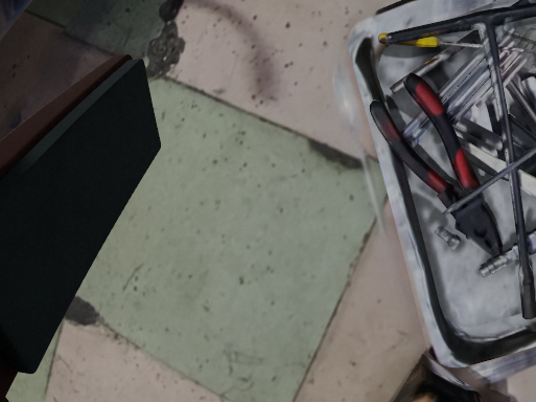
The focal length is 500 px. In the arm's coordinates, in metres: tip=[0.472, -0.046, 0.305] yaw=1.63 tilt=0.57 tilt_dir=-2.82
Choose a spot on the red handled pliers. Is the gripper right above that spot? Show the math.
Red handled pliers: at (446, 197)
Spot straight below the gripper: (409, 153)
Gap right in the image ≈ 0.032 m
Gap up in the image ≈ -0.041 m
Image right, in the arm's axes = (cos(yaw), sin(yaw)) = (cos(1.63), sin(1.63)) = (-0.059, 0.998)
Image up, in the arm's axes = (-sin(yaw), cos(yaw)) = (-0.998, -0.059)
Move = gap right · image right + gap up · image up = 0.032 · (-0.059, 0.998) + (-0.041) · (-0.998, -0.059) = (0.039, 0.034) m
New position = tip + move = (0.472, -0.046) + (0.039, 0.034) = (0.511, -0.012) m
Length of the move = √(0.039² + 0.034²) = 0.052 m
Lined up (within 0.02 m)? 0.052 ≥ 0.02, so no
